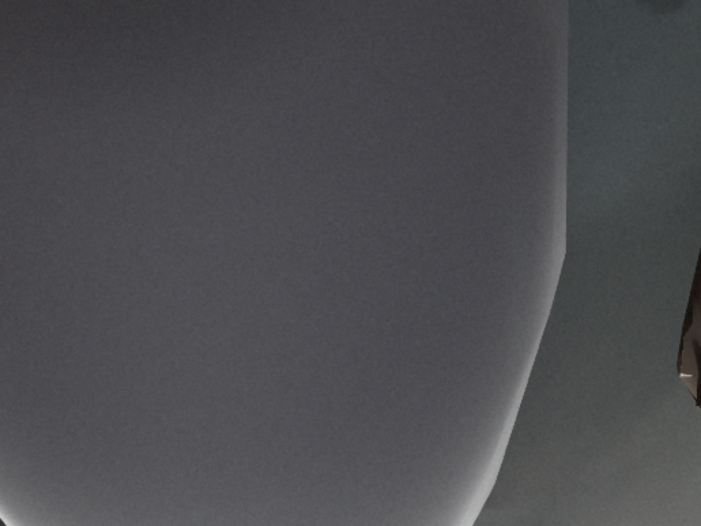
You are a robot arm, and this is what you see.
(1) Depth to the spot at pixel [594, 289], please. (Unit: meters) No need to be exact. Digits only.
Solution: 0.13
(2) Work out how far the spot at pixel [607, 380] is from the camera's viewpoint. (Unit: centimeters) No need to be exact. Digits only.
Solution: 15
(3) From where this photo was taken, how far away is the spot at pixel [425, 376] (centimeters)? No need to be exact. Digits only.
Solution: 5
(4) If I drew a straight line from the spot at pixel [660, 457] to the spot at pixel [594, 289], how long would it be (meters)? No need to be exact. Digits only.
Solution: 0.06
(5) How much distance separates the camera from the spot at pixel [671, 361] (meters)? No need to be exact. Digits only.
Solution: 0.15
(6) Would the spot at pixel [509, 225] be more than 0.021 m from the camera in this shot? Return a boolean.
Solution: true
